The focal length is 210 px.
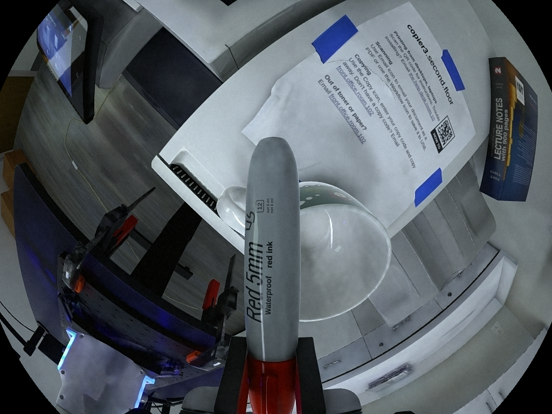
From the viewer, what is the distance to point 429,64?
0.525 feet

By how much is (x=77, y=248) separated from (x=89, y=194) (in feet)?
5.32

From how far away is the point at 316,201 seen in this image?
132mm

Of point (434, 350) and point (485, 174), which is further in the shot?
point (434, 350)

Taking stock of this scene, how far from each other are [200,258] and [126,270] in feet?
2.63

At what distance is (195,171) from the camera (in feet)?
0.71

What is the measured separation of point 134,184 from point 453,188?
62.03 inches

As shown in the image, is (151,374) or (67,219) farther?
(151,374)

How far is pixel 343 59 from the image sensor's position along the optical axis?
163 millimetres

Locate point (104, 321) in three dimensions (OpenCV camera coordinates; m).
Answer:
(-0.275, 0.182, 0.211)

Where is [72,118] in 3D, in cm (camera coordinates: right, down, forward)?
(-153.9, -66.6, 90.4)

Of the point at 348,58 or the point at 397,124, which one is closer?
the point at 348,58

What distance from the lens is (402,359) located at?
782 mm

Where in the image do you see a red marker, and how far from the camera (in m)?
(264,305), 0.064 m

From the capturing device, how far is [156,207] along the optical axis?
48.96 inches

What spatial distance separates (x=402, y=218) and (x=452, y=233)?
195 millimetres

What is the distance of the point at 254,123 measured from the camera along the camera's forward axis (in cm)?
18.5

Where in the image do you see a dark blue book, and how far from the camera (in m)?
(504, 179), 0.180 m

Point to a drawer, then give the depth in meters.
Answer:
[355,357], 0.863 meters

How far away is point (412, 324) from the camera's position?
2.544 ft
